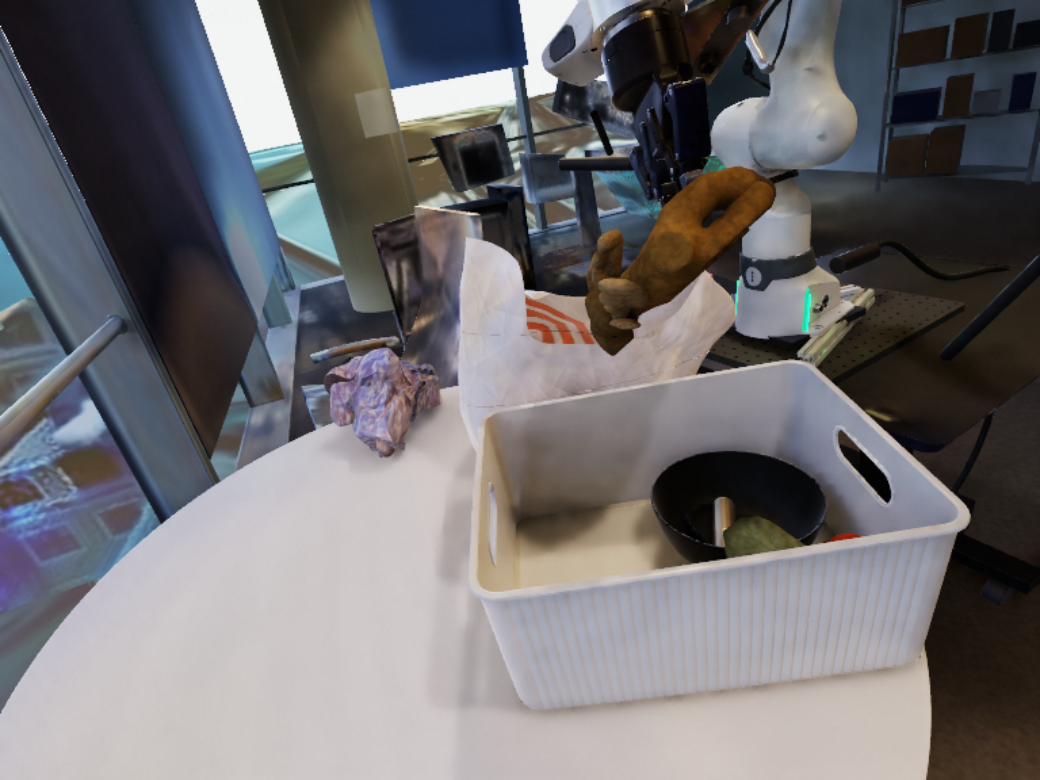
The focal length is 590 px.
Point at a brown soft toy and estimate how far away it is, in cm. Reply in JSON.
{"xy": [618, 301], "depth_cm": 50.7}
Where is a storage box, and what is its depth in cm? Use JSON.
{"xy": [582, 587], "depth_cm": 43.9}
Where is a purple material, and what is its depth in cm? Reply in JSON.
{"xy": [392, 398], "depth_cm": 99.1}
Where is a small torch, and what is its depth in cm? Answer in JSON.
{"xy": [727, 508], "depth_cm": 67.9}
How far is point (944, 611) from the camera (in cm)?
138.4
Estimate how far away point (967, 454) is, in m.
1.86
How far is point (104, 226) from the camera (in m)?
1.46
